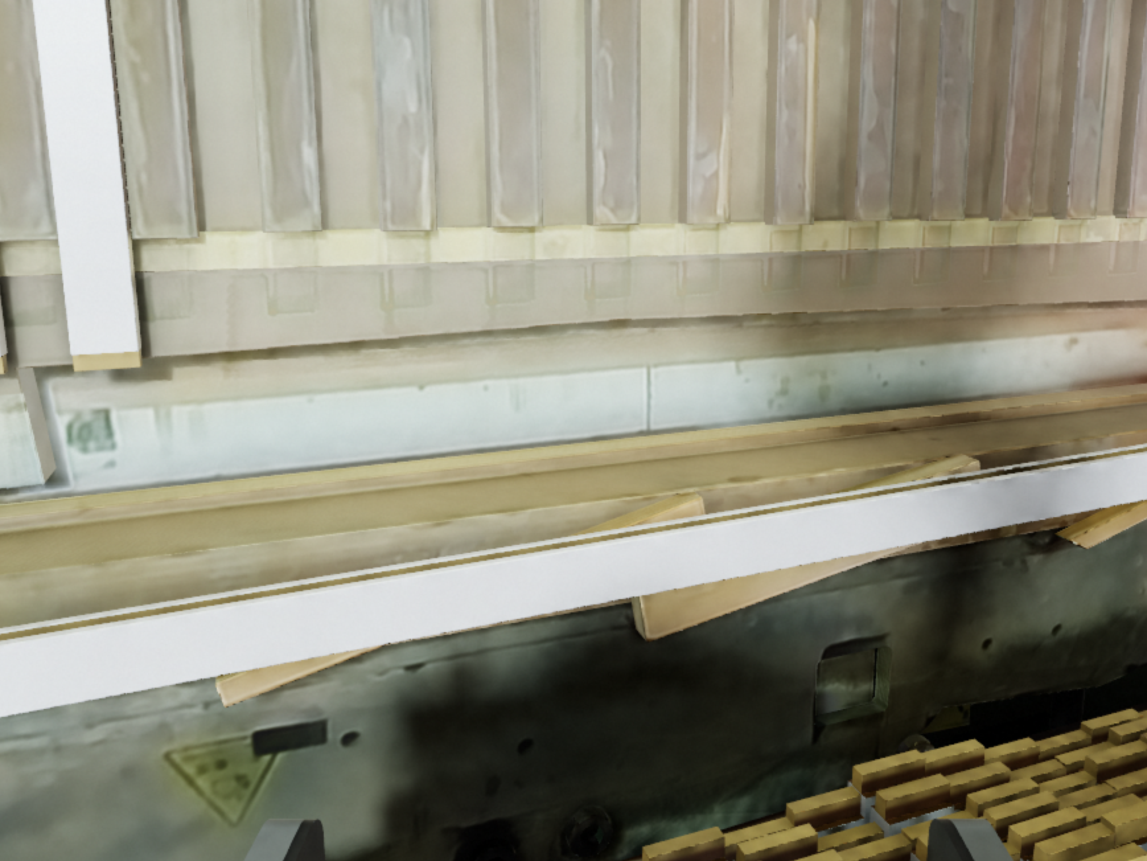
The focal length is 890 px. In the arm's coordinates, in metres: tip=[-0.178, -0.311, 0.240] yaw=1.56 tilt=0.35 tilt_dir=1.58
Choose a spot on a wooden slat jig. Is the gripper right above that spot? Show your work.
Wooden slat jig: pixel (706, 128)
Spot straight below the gripper: (384, 405)
Offset right in the picture ≈ 0.145 m
Offset up in the picture ≈ 0.127 m
Picture right, in the arm's axes = (cos(yaw), sin(yaw)) = (cos(1.56), sin(1.56)) = (0.011, 1.000)
Picture up, in the arm's axes = (-sin(yaw), cos(yaw)) = (-1.000, 0.011)
Move = offset right · picture right + offset up · picture up = 0.145 · (0.011, 1.000) + 0.127 · (-1.000, 0.011) = (-0.125, 0.146) m
New position = tip + move = (-0.178, -0.311) + (-0.125, 0.146) = (-0.303, -0.165) m
Length of the move = √((-0.125)² + 0.146²) = 0.192 m
Lined up (within 0.02 m)? 0.192 ≥ 0.02, so no
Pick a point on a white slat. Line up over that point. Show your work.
White slat: pixel (82, 139)
Spot straight below the gripper: (384, 405)
Offset right in the picture ≈ -0.107 m
Offset up in the picture ≈ 0.115 m
Picture right, in the arm's axes = (cos(yaw), sin(yaw)) = (cos(1.56), sin(1.56)) = (0.011, 1.000)
Picture up, in the arm's axes = (-sin(yaw), cos(yaw)) = (-1.000, 0.011)
Move = offset right · picture right + offset up · picture up = -0.107 · (0.011, 1.000) + 0.115 · (-1.000, 0.011) = (-0.116, -0.106) m
New position = tip + move = (-0.178, -0.311) + (-0.116, -0.106) = (-0.294, -0.417) m
Length of the move = √((-0.116)² + (-0.106)²) = 0.157 m
Lined up before the move (within 0.02 m)? 0.157 ≥ 0.02, so no
